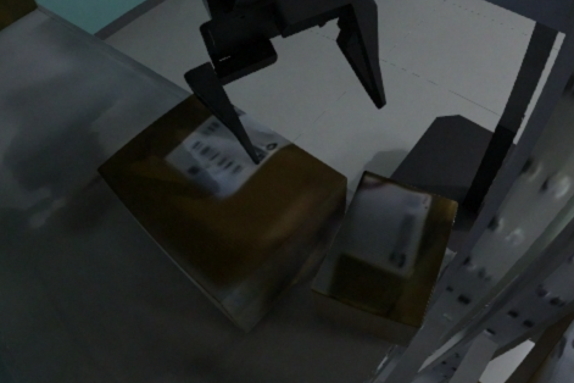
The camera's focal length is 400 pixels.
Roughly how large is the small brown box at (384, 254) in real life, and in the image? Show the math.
True span ≈ 12.6 cm
Endpoints: (357, 330), (409, 185)
Span in pixels = sqrt((409 - 357)^2 + (330 - 185)^2) = 154 px
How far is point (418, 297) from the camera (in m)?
0.269
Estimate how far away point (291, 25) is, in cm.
26.0
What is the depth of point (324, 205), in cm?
30.5
